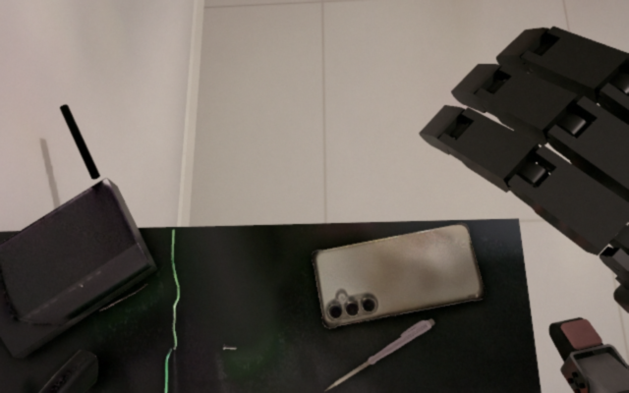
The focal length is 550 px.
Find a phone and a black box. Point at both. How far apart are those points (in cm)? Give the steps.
Phone: pixel (341, 279), depth ≈ 58.6 cm
Black box: pixel (103, 263), depth ≈ 58.6 cm
Gap across the image ≈ 25.5 cm
Depth gap = 58.6 - 58.6 = 0.0 cm
Distance = √(gap across the image² + depth gap²) = √(25.5² + 0.0²) = 25.5 cm
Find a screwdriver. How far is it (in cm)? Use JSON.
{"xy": [414, 332], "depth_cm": 56.6}
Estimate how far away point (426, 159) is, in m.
1.509
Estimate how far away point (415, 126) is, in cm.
154.2
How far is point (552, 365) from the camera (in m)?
1.319
